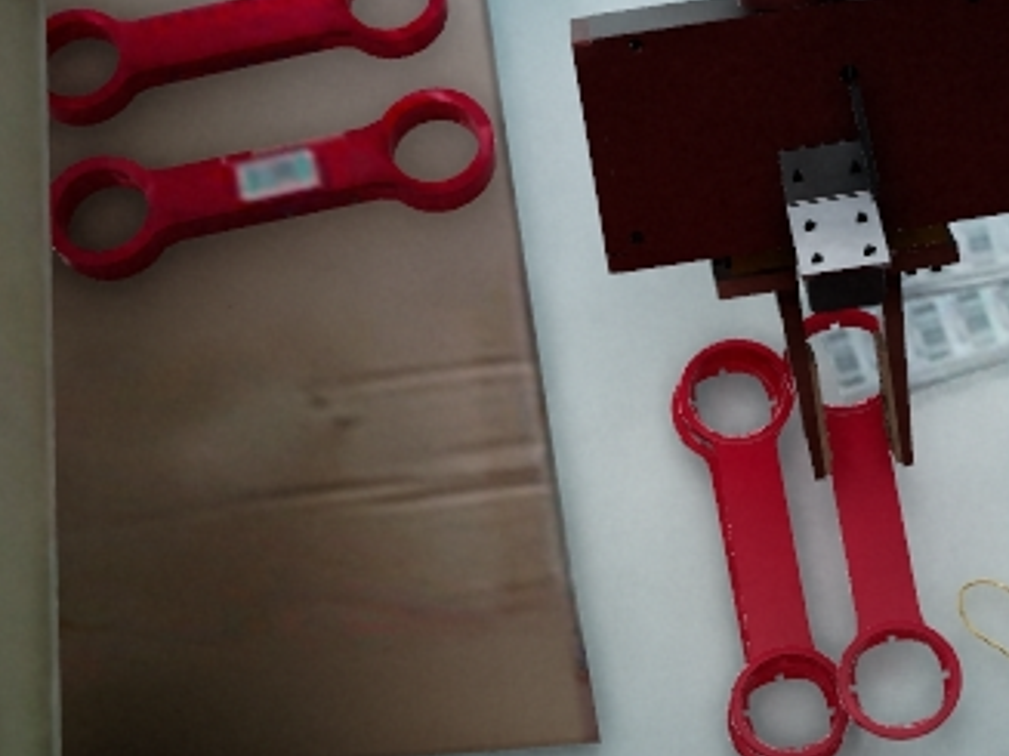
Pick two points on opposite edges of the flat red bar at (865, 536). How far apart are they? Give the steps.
Real size ≈ 11.5 cm
Endpoints: (834, 404), (913, 736)
Size in pixels = √((913 - 834)² + (736 - 404)²) = 341 px
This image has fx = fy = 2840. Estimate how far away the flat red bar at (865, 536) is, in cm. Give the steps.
Distance = focal length · real size / size in pixels = 2840 · 11.5 / 341 = 95.8 cm
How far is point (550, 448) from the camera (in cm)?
96.4
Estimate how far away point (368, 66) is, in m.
1.01
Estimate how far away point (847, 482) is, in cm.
92.8
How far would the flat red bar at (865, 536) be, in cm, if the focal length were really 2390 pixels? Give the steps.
Distance = focal length · real size / size in pixels = 2390 · 11.5 / 341 = 80.6 cm
